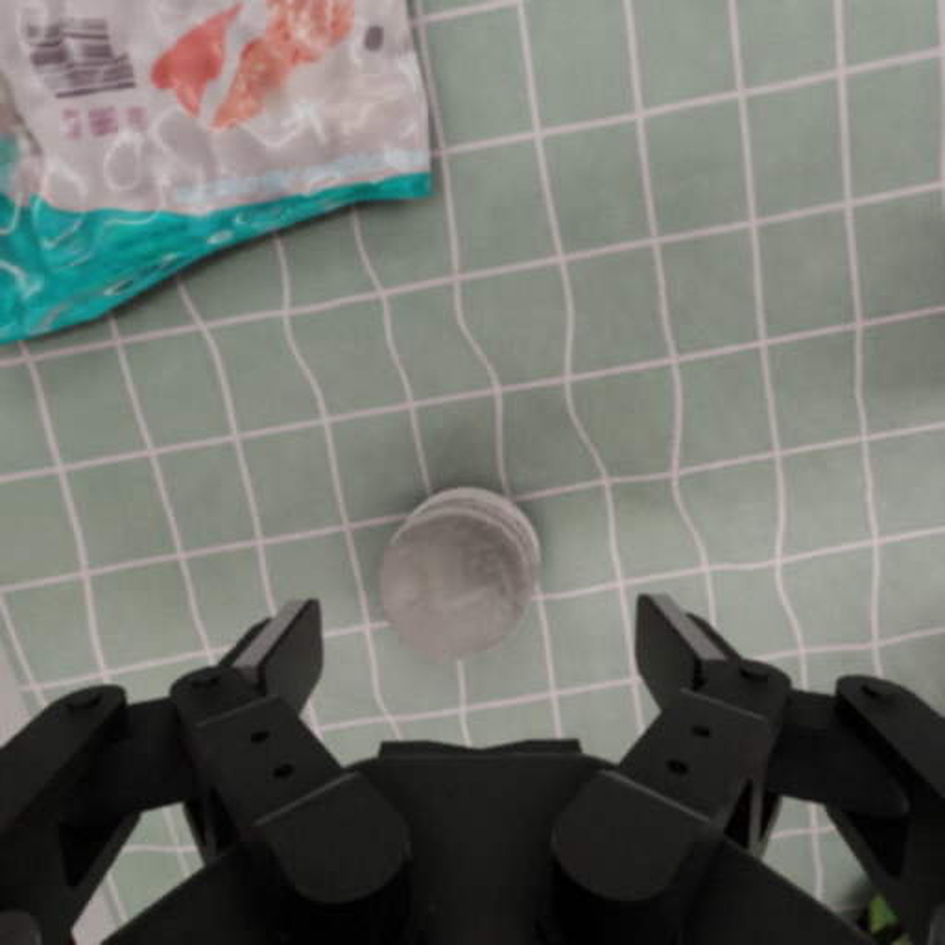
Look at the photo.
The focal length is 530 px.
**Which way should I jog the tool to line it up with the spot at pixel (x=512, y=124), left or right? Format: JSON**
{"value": "right"}

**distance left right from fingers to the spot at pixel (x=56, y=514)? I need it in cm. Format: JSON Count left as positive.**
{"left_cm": 19.3}

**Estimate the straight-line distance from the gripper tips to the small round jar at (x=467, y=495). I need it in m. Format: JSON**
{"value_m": 0.080}

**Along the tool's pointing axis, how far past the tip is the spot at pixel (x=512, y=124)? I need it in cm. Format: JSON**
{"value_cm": 9.4}

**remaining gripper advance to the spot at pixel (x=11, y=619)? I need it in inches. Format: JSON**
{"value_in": 3.8}

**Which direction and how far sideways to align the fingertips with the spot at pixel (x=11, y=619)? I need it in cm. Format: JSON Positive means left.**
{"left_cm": 22.0}

